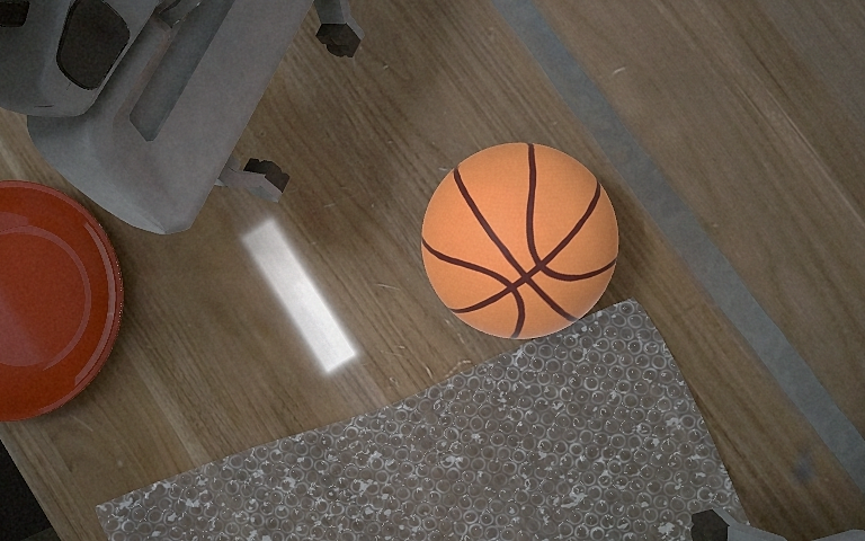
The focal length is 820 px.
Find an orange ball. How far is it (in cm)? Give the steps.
Pixel: (544, 255)
Opposite edges: (421, 241), (618, 241)
Size in pixels = 618 − 421 = 197 px
True size ≈ 11.1 cm
Depth = focal length × true size / size in pixels = 820 × 11.1 / 197 = 46.2 cm
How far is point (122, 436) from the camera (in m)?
0.563
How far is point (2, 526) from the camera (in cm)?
87.5
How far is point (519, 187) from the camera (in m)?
0.438
